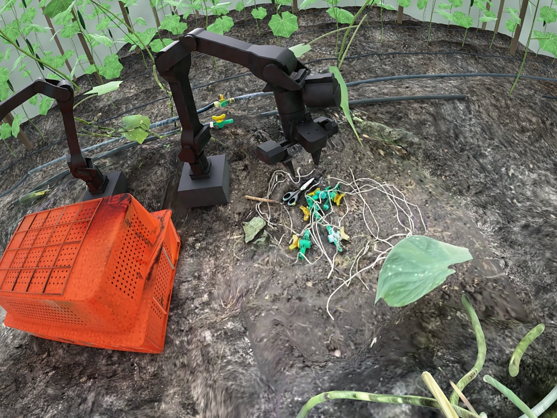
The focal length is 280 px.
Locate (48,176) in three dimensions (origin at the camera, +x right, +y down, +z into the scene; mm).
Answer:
(-1308, -187, 1226)

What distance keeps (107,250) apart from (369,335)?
0.584 meters

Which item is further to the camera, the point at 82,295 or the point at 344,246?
the point at 344,246

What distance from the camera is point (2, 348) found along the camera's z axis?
22.00 inches

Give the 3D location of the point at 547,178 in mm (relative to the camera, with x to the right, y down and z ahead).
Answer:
(1087, -124, 766)

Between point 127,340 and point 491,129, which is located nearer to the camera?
point 127,340

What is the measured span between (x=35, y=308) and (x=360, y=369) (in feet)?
2.426

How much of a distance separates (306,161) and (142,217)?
0.554 m

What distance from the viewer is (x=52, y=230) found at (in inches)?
23.05

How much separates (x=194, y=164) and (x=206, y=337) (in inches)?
18.50

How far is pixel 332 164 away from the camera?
3.033 feet

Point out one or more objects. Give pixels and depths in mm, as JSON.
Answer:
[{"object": "grey pipe", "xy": [451, 97], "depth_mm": 978}, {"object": "valve", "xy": [300, 242], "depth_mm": 757}, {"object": "orange plastic crate", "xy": [119, 252], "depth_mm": 539}]

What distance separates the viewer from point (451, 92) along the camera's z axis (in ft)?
3.315

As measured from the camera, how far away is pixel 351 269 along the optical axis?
0.679 m

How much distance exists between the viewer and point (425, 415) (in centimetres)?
28.2

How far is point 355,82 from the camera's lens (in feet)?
3.836

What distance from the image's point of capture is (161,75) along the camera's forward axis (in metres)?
0.546

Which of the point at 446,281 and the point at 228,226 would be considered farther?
the point at 228,226
